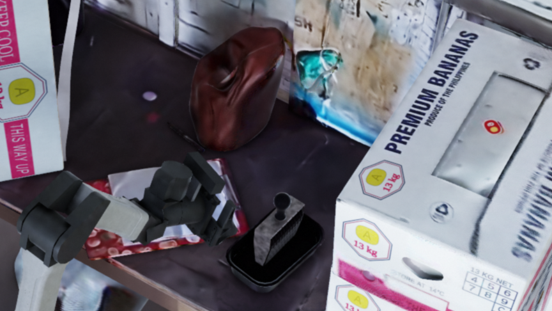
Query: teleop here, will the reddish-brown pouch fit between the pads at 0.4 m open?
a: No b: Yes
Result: b
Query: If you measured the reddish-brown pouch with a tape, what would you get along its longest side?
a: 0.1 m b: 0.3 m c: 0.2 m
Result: b
